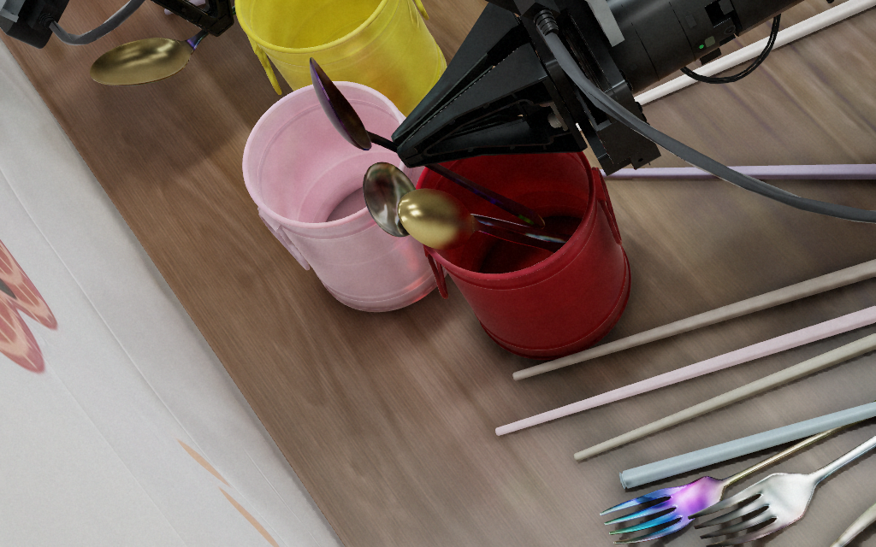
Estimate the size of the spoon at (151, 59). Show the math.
Real span ≈ 6.1 cm
Edges: (90, 70), (193, 53)
Span in the image = √((193 - 90)² + (70 - 53)²) = 104 px
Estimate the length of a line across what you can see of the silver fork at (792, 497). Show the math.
Real span ≈ 2.5 cm
Edges: (779, 472), (802, 516)
Span in the image = √((802 - 779)² + (516 - 472)²) = 50 px
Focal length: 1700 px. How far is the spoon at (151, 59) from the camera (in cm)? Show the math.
Depth = focal length × real span / span in the image = 1700 × 6.1 / 104 = 99.7 cm
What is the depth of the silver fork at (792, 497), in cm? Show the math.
Depth = focal length × real span / span in the image = 1700 × 2.5 / 50 = 85.0 cm
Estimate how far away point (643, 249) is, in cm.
92.7
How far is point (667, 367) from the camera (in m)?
0.892
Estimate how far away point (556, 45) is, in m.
0.662
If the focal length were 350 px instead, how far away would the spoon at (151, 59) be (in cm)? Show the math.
Depth = focal length × real span / span in the image = 350 × 6.1 / 104 = 20.5 cm
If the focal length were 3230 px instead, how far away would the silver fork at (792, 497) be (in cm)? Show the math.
Depth = focal length × real span / span in the image = 3230 × 2.5 / 50 = 161.5 cm
